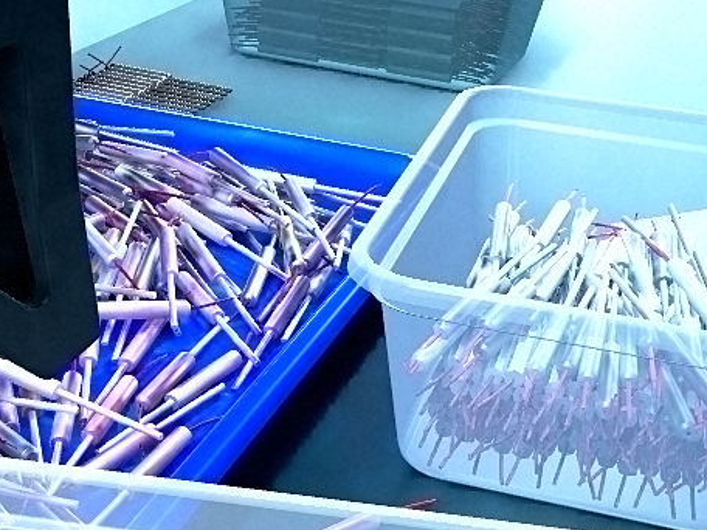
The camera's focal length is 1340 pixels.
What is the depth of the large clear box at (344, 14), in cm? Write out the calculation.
Real size ~ 17.5 cm
Edges: (225, 11), (536, 20)
Size in the image = sqrt((536 - 225)**2 + (20 - 11)**2) = 311 px
Distance from the camera = focal length * real size / size in the image = 1340 * 17.5 / 311 = 75.4 cm
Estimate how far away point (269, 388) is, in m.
0.38
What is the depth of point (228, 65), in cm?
75.4
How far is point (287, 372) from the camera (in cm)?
38.8
